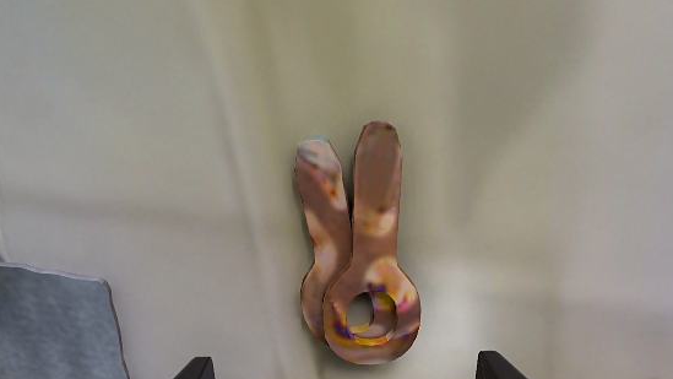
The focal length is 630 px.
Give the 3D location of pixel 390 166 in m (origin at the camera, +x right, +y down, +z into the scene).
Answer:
(0.010, -0.004, 0.115)

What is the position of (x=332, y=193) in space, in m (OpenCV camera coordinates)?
(-0.001, 0.001, 0.119)

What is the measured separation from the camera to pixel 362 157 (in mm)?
114

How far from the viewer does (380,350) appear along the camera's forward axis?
0.433ft

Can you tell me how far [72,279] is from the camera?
0.13m

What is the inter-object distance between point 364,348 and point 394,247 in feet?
0.08

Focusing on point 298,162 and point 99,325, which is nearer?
point 298,162

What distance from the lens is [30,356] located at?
0.15 metres

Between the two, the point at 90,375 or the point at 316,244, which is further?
the point at 90,375

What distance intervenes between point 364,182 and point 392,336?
0.04 metres

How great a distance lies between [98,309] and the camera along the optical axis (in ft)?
0.45

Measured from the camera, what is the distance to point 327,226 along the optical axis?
12.2cm

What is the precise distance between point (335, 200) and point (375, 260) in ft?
0.05

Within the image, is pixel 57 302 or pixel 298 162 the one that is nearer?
pixel 298 162

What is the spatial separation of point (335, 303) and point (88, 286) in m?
0.05

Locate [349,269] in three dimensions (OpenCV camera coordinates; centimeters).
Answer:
(0.3, 1.6, 12.3)

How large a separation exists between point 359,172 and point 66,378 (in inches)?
3.56

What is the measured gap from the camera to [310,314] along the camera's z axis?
0.13 metres

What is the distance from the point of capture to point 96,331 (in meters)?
0.14

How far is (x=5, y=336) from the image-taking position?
5.64 inches
